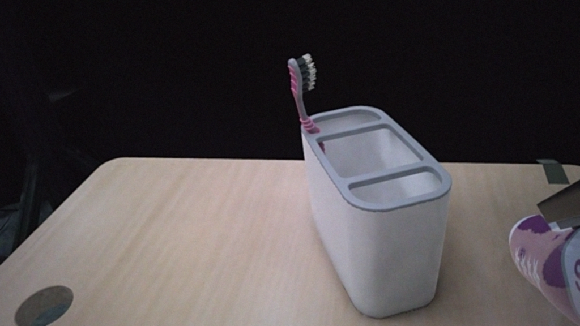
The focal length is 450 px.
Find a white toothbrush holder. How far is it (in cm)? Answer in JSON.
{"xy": [403, 215], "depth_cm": 29.7}
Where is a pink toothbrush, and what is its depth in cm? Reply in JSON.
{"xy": [299, 71], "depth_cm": 34.5}
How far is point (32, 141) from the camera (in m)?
1.262
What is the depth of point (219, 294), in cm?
39.2
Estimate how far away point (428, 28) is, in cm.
136.2
